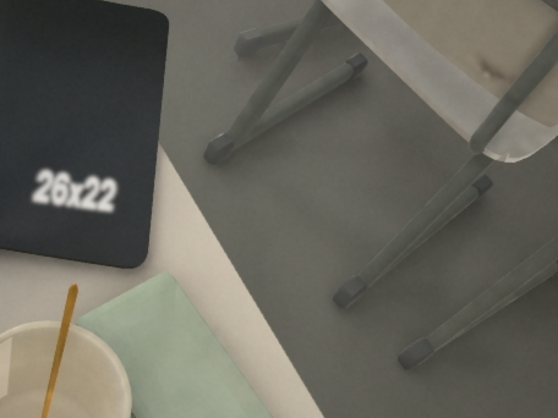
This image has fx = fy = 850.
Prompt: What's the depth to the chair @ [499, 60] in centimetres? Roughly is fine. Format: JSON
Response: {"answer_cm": 105}

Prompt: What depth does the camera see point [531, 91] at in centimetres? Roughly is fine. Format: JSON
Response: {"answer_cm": 104}

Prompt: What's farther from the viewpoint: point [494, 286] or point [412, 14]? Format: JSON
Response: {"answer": "point [494, 286]"}

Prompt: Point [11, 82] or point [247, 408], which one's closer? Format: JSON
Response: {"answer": "point [247, 408]"}

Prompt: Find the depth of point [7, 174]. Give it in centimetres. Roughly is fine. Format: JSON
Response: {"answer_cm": 54}

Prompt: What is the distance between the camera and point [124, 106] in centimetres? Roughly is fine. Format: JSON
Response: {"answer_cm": 60}

